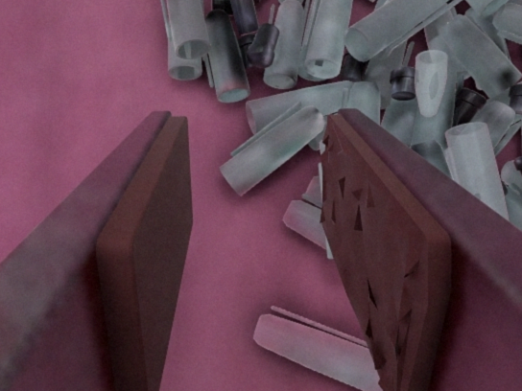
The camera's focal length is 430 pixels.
- Estimate how far point <210, 38> sits to the left or right of the gripper tips.
- Left by 0.5 in.
- In the picture from the camera on the wrist, what's the up/down difference between point <210, 38> and the gripper's direction line?
- Up by 0.7 in.
- what depth is point <210, 38> at
- 5.4 in.
